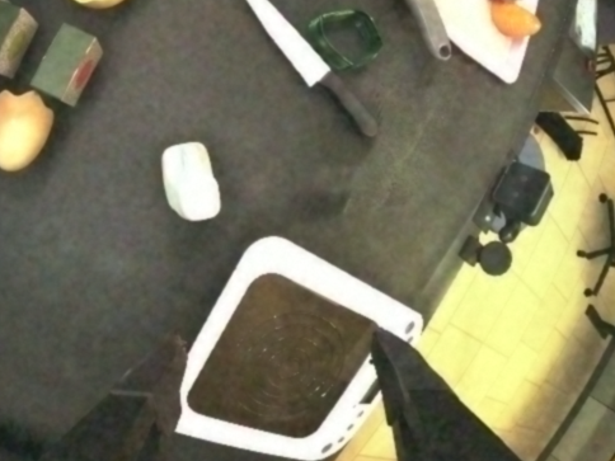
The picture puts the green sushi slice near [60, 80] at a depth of 15.6cm.
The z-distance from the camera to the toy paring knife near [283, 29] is 22.5cm.
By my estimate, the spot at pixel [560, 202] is 162.5cm from the camera.
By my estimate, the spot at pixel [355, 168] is 27.5cm from the camera.
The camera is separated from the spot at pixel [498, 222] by 77.1cm.
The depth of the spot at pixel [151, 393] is 8.4cm.
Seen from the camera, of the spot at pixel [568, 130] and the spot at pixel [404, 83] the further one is the spot at pixel [568, 130].
